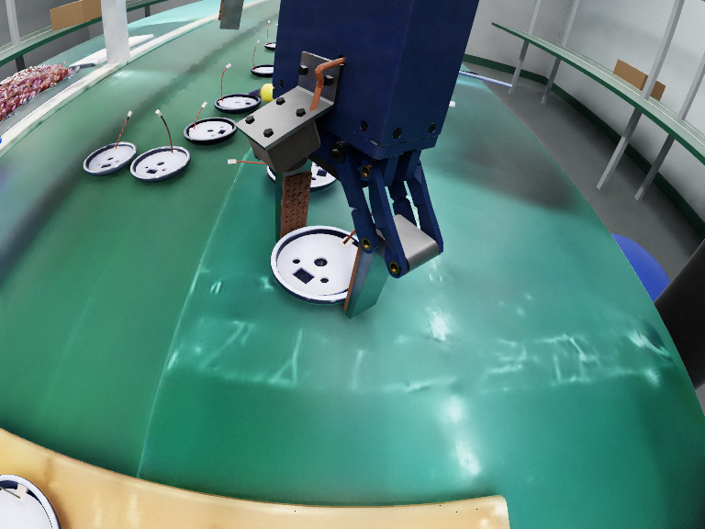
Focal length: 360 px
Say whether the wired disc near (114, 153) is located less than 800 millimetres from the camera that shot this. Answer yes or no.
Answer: Yes
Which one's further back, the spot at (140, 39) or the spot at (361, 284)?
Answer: The spot at (140, 39)
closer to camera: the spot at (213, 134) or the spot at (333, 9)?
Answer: The spot at (333, 9)
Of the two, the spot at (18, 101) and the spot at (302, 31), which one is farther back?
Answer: The spot at (18, 101)
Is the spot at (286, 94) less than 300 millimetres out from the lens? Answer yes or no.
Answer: Yes
